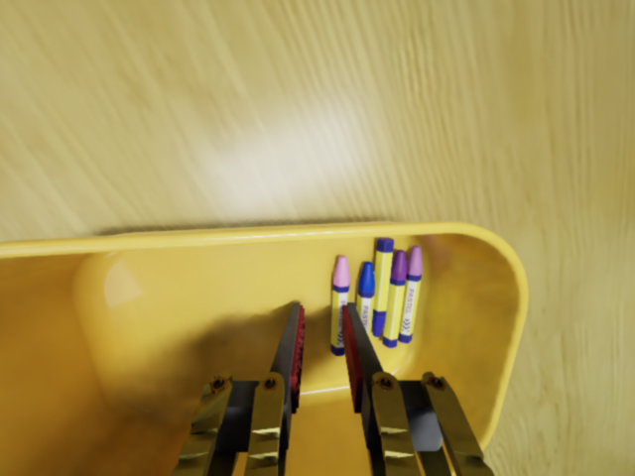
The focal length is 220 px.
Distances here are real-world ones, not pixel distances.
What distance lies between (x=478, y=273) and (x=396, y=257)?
0.150ft

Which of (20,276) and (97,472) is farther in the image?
(97,472)

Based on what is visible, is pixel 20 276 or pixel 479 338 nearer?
pixel 20 276

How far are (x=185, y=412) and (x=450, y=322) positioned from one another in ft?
0.65

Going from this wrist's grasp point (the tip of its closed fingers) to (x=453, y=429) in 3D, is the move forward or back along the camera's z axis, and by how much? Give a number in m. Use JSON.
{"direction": "back", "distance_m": 0.079}

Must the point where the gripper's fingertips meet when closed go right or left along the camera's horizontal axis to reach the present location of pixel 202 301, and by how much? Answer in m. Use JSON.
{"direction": "left", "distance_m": 0.079}

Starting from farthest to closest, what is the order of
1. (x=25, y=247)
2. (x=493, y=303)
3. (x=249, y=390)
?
(x=493, y=303) → (x=249, y=390) → (x=25, y=247)

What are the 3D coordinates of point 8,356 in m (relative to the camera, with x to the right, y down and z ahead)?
(-0.137, 0.052, 0.097)

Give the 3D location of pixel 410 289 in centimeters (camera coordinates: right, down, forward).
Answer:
(6.5, 3.6, 15.2)

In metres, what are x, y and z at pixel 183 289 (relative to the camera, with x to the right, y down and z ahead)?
(-0.085, 0.032, 0.139)

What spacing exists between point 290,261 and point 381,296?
67 mm

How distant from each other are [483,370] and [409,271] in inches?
2.58

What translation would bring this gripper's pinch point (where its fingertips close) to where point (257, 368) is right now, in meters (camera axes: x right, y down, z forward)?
(-0.048, 0.041, 0.014)

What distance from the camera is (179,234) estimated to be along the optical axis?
7.2 centimetres

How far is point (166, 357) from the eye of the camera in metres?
0.15

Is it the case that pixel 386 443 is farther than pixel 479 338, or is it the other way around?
pixel 479 338

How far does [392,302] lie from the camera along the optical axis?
15.4cm

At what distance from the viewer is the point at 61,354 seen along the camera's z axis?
117mm

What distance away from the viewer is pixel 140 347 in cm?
14.4

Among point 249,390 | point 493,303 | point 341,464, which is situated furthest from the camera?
point 341,464

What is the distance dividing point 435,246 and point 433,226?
62mm

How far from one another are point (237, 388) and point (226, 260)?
7.3 cm

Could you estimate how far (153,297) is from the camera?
0.14 m

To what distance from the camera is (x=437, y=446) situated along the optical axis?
86mm

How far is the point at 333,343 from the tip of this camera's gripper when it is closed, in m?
0.02

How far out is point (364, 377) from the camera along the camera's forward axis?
0.304 ft

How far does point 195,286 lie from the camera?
0.14 metres
